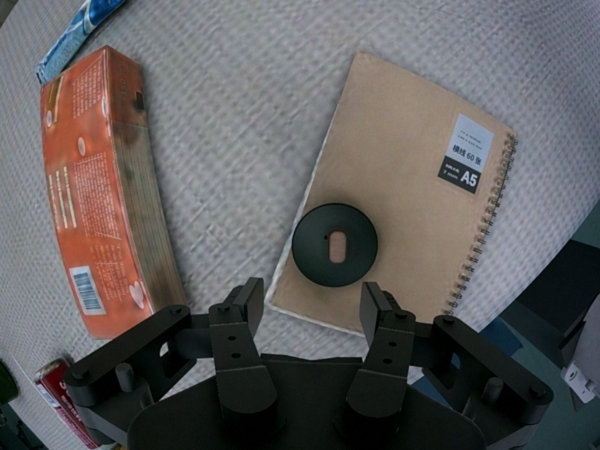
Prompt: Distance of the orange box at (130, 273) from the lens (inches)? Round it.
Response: 7

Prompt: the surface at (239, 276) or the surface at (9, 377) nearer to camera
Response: surface at (239, 276)

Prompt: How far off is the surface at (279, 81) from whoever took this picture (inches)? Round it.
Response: 8

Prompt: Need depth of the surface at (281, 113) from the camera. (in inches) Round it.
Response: 8

